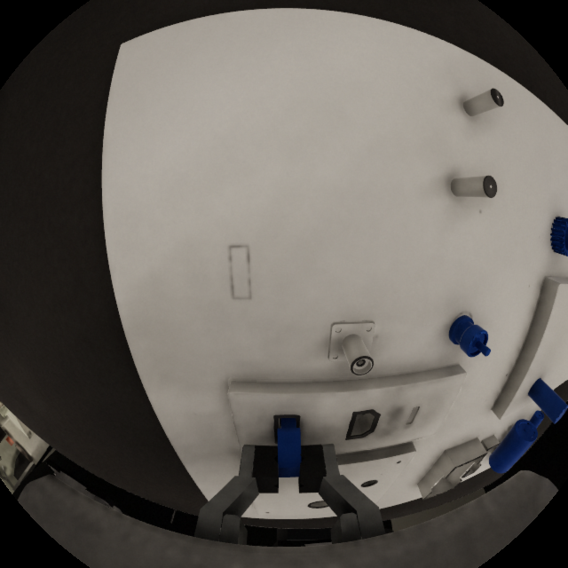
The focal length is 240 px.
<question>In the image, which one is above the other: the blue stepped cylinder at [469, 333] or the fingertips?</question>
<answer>The blue stepped cylinder at [469, 333].</answer>
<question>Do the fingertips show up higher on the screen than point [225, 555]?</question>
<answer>Yes.</answer>
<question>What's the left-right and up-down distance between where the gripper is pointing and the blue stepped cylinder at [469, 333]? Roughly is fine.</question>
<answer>8 cm right, then 5 cm up.</answer>
